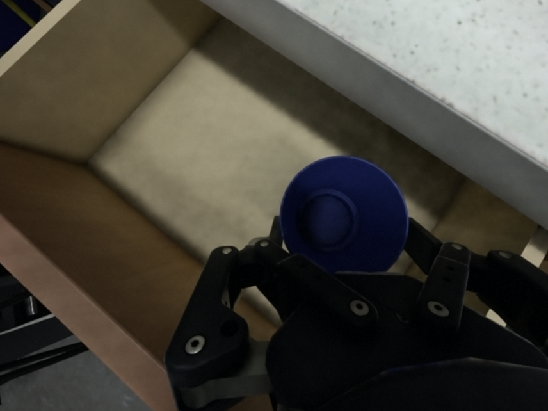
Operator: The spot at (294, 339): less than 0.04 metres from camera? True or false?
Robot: false
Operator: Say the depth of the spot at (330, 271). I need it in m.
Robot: around 0.138 metres
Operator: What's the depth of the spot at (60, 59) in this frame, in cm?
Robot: around 18.8 centimetres
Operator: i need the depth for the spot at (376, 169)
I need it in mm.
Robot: around 125 millimetres
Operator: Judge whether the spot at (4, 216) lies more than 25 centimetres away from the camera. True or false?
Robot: false
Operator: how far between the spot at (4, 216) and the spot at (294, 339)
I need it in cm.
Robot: around 17.4 centimetres
